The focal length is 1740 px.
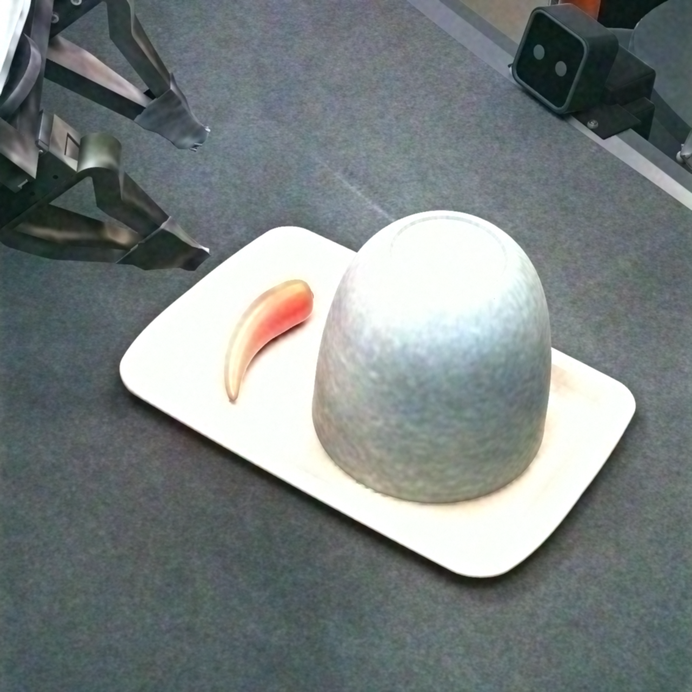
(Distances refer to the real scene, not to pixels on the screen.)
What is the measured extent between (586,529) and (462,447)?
0.227ft

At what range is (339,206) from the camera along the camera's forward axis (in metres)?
0.894

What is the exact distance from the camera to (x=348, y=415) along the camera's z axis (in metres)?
0.735

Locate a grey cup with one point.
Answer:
[453, 338]

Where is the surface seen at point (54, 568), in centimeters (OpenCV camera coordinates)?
(-12.0, 9.2, 71.5)

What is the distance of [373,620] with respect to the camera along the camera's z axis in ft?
2.313

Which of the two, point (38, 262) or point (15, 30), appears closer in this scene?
point (15, 30)

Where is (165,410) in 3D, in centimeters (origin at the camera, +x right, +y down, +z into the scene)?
(-8.0, 2.8, 76.6)

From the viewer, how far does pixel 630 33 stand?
5.084ft

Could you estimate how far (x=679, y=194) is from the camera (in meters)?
0.920

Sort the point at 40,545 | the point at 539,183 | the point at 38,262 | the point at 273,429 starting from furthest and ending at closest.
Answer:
the point at 539,183, the point at 38,262, the point at 273,429, the point at 40,545

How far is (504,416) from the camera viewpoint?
72.4 centimetres

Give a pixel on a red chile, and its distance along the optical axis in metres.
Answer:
[280,310], 0.806 metres

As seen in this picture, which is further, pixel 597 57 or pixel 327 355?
pixel 597 57

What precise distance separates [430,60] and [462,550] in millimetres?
362

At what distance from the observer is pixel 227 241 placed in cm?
86.9

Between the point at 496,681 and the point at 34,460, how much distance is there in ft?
0.732

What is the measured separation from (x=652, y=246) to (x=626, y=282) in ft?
0.108

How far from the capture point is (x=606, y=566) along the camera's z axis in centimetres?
73.2
